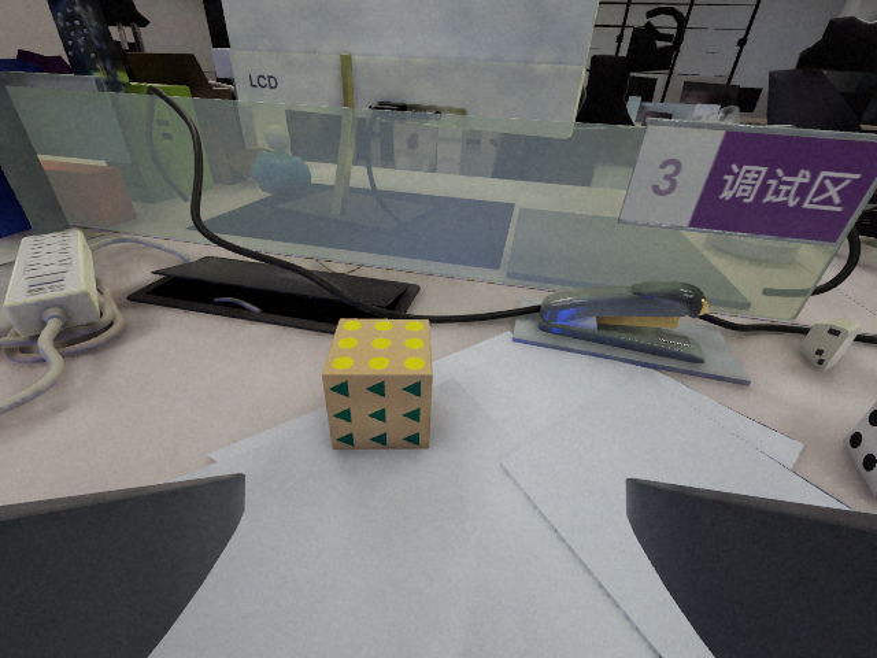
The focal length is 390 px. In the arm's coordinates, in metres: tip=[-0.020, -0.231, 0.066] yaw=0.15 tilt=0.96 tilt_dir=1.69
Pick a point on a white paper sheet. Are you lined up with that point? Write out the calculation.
White paper sheet: at (504, 369)
Where the gripper would land if it went straight down: below the image
Offset right in the image ≈ 0.058 m
Offset up in the image ≈ 0.187 m
Image right, in the arm's axes = (cos(yaw), sin(yaw)) = (cos(0.15), sin(0.15)) = (0.989, 0.149)
Image up, in the arm's axes = (-sin(yaw), cos(yaw)) = (-0.149, 0.989)
Move = offset right × image right + offset up × image up = 0.058 × (0.989, 0.149) + 0.187 × (-0.149, 0.989) = (0.029, 0.194) m
Target = tip + move = (-0.020, -0.231) + (0.029, 0.194) = (0.009, -0.037) m
Length of the move = √(0.029² + 0.194²) = 0.196 m
Lined up (within 0.02 m)? 0.196 ≥ 0.02, so no
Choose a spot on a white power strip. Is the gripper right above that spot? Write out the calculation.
White power strip: at (51, 278)
Where the gripper would land if it went straight down: below the image
Offset right in the image ≈ -0.293 m
Offset up in the image ≈ 0.218 m
Image right, in the arm's axes = (cos(yaw), sin(yaw)) = (cos(0.15), sin(0.15)) = (0.989, 0.149)
Image up, in the arm's axes = (-sin(yaw), cos(yaw)) = (-0.149, 0.989)
Move = offset right × image right + offset up × image up = -0.293 × (0.989, 0.149) + 0.218 × (-0.149, 0.989) = (-0.322, 0.172) m
Target = tip + move = (-0.020, -0.231) + (-0.322, 0.172) = (-0.342, -0.059) m
Length of the move = √((-0.322)² + 0.172²) = 0.365 m
Lined up (within 0.02 m)? 0.365 ≥ 0.02, so no
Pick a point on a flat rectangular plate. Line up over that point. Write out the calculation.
Flat rectangular plate: at (524, 332)
Where the gripper would land if it went straight down: below the image
Offset right in the image ≈ 0.081 m
Offset up in the image ≈ 0.236 m
Image right, in the arm's axes = (cos(yaw), sin(yaw)) = (cos(0.15), sin(0.15)) = (0.989, 0.149)
Image up, in the arm's axes = (-sin(yaw), cos(yaw)) = (-0.149, 0.989)
Move = offset right × image right + offset up × image up = 0.081 × (0.989, 0.149) + 0.236 × (-0.149, 0.989) = (0.045, 0.245) m
Target = tip + move = (-0.020, -0.231) + (0.045, 0.245) = (0.025, 0.014) m
Length of the move = √(0.045² + 0.245²) = 0.249 m
Lined up before moving (within 0.02 m)? 0.249 ≥ 0.02, so no
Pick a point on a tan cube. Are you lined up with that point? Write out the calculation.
Tan cube: at (396, 365)
Where the gripper would land if it went straight down: below the image
Offset right in the image ≈ -0.018 m
Offset up in the image ≈ 0.113 m
Image right, in the arm's axes = (cos(yaw), sin(yaw)) = (cos(0.15), sin(0.15)) = (0.989, 0.149)
Image up, in the arm's axes = (-sin(yaw), cos(yaw)) = (-0.149, 0.989)
Move = offset right × image right + offset up × image up = -0.018 × (0.989, 0.149) + 0.113 × (-0.149, 0.989) = (-0.035, 0.109) m
Target = tip + move = (-0.020, -0.231) + (-0.035, 0.109) = (-0.055, -0.122) m
Length of the move = √((-0.035)² + 0.109²) = 0.114 m
Lined up (within 0.02 m)? 0.114 ≥ 0.02, so no
